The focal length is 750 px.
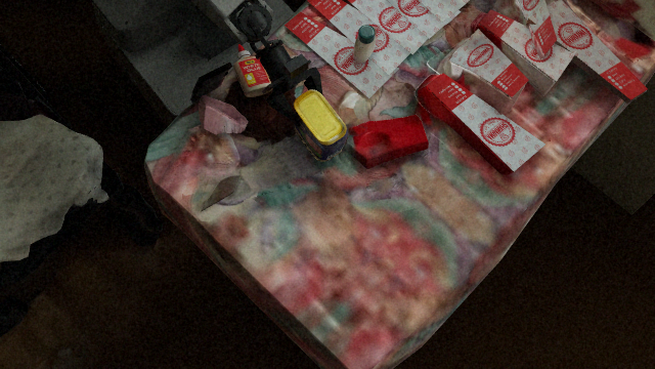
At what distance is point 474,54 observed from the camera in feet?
5.427

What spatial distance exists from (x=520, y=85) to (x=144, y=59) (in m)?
1.180

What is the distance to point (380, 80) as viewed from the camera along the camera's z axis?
1666mm

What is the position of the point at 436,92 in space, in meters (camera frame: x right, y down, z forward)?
(0.232, -0.195, 1.605)

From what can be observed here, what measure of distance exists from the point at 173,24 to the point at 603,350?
1.586 m

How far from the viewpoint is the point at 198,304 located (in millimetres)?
2197

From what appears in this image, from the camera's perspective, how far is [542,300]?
2.233m

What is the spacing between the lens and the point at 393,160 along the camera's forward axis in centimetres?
159.6

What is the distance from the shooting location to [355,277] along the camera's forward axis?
58.49 inches

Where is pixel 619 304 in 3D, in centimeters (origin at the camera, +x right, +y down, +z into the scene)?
(86.5, 35.6, 223.5)

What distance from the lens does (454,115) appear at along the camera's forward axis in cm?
159.0

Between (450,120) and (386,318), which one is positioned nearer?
(386,318)

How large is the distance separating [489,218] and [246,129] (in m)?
0.543

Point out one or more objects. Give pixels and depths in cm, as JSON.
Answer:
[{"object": "paper bag", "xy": [323, 36], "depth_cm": 171.3}]

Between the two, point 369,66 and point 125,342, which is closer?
point 369,66

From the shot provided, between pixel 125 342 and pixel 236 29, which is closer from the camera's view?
pixel 236 29

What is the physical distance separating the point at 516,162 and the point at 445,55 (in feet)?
1.013

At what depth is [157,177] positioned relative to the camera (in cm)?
156.0
